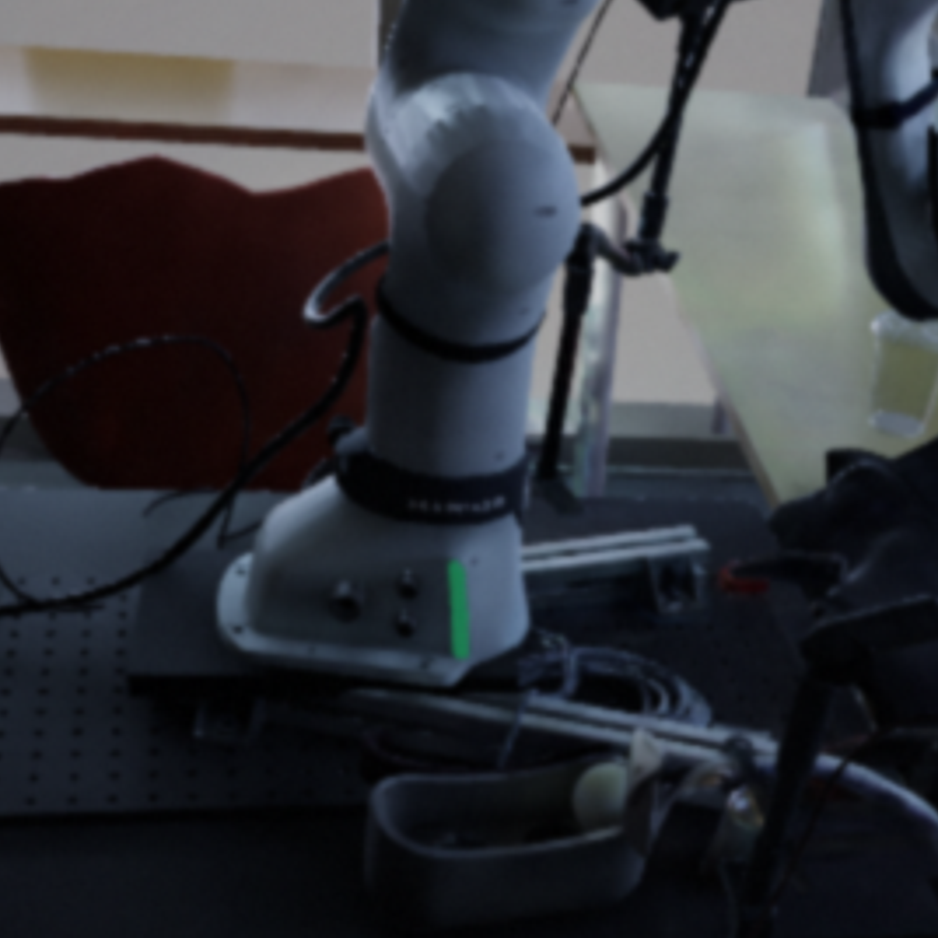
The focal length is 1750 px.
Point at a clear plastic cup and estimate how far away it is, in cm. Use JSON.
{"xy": [908, 407], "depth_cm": 186.2}
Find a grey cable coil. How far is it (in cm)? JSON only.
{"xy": [701, 715], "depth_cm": 127.8}
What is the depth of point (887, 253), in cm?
116.8
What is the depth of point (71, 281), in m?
2.25
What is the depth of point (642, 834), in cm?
105.8
